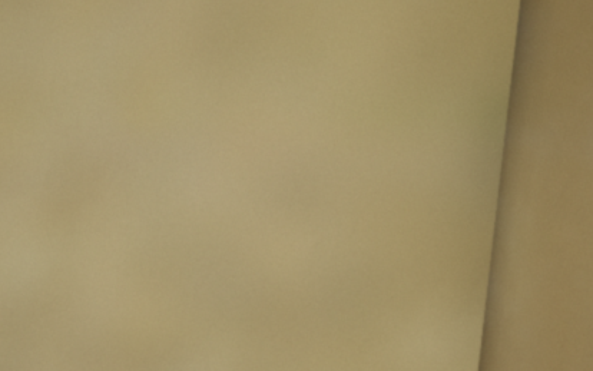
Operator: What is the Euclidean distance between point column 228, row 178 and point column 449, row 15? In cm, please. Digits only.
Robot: 37
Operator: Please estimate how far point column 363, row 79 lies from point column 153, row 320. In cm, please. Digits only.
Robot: 46
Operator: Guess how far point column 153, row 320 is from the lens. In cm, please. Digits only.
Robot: 119
